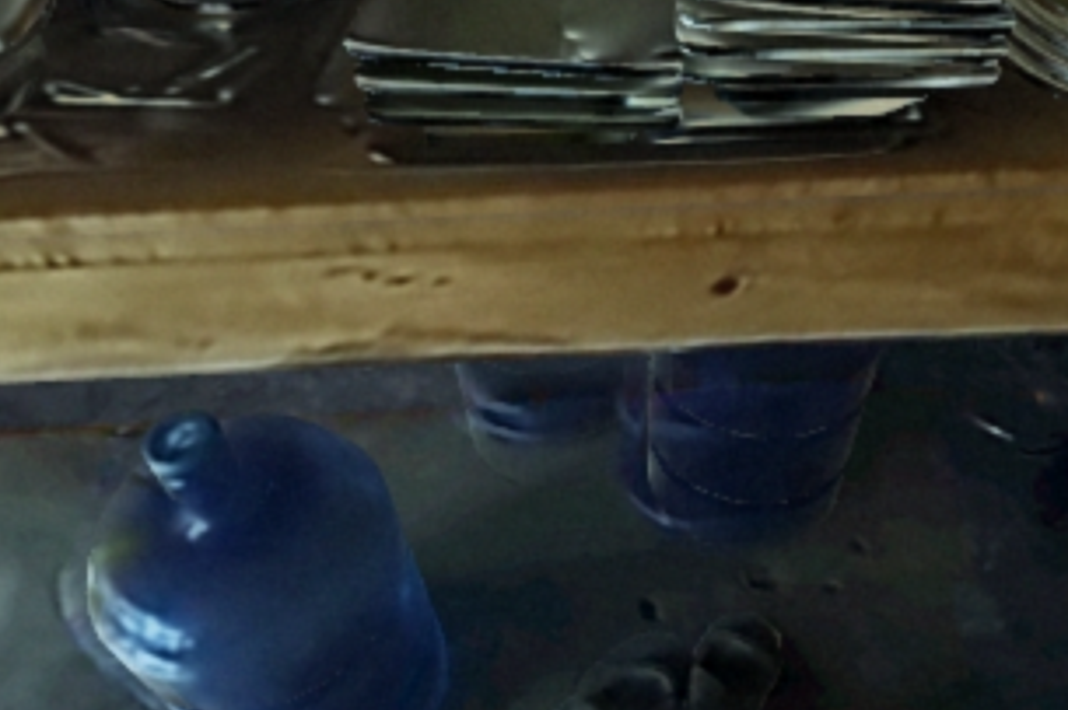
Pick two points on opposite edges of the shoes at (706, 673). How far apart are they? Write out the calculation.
Physical span ≈ 20.6 cm
Opposite edges: (589, 673), (779, 673)
Span in the image = 779 − 589 = 190 px
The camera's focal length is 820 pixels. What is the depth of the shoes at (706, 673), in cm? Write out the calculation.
Distance = focal length × physical span ÷ span in the image = 820 × 20.6 ÷ 190 = 88.9 cm
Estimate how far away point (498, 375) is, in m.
0.949
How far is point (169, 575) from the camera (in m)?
0.615
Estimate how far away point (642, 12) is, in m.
0.313
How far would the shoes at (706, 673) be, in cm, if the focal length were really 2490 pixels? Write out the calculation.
Distance = focal length × physical span ÷ span in the image = 2490 × 20.6 ÷ 190 = 270.0 cm
